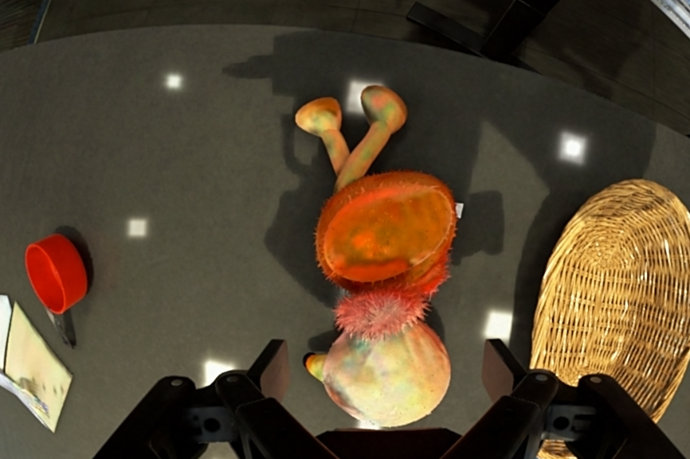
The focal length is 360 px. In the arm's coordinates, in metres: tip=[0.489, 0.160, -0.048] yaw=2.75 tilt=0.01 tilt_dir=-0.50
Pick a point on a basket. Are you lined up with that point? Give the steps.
Basket: pixel (629, 204)
Spot straight below the gripper: (385, 328)
Offset right in the image: about 0.182 m
Offset up in the image: about 0.070 m
Image right, in the arm's axes = (cos(yaw), sin(yaw)) = (cos(2.75), sin(2.75)) = (-0.924, 0.382)
Image up, in the arm's axes = (-sin(yaw), cos(yaw)) = (-0.382, -0.924)
Move = offset right * image right + offset up * image up = 0.182 * (-0.924, 0.382) + 0.070 * (-0.382, -0.924) = (-0.195, 0.005) m
Goal = tip + move = (0.489, 0.160) + (-0.195, 0.005) = (0.294, 0.165) m
Length of the move = sqrt((-0.195)^2 + 0.005^2) = 0.195 m
Lined up (within 0.02 m)? 0.195 >= 0.02, so no
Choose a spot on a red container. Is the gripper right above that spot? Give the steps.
Red container: pixel (64, 286)
Spot straight below the gripper: (385, 328)
Offset right in the image: about -0.282 m
Offset up in the image: about 0.002 m
Image right, in the arm's axes = (cos(yaw), sin(yaw)) = (cos(2.75), sin(2.75)) = (-0.924, 0.382)
Image up, in the arm's axes = (-sin(yaw), cos(yaw)) = (-0.382, -0.924)
Move = offset right * image right + offset up * image up = -0.282 * (-0.924, 0.382) + 0.002 * (-0.382, -0.924) = (0.260, -0.110) m
Goal = tip + move = (0.489, 0.160) + (0.260, -0.110) = (0.749, 0.050) m
Length of the move = sqrt(0.260^2 + (-0.110)^2) = 0.282 m
Lined up (within 0.02 m)? 0.282 >= 0.02, so no
